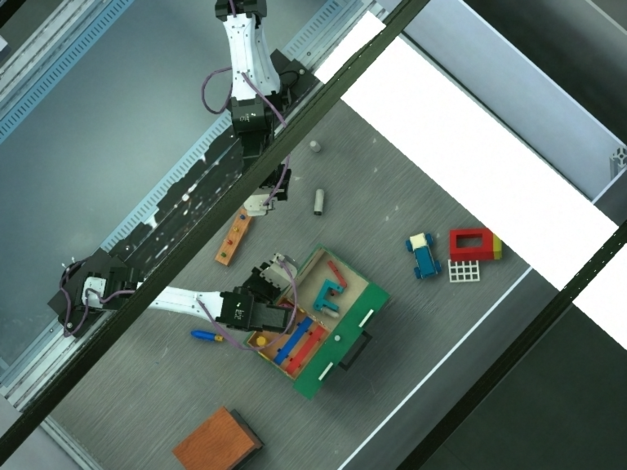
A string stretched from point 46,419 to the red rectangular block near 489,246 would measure one hundred ten centimetres.
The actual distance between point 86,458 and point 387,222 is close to eighty-eight centimetres.
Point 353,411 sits four hundred three centimetres from the camera.
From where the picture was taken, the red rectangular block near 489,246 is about three hundred ninety-eight centimetres away.
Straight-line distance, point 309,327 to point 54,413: sixty-three centimetres.
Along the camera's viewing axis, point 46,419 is four hundred nineteen centimetres out.
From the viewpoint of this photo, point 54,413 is four hundred fourteen centimetres away.
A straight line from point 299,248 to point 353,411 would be thirty-nine centimetres long.
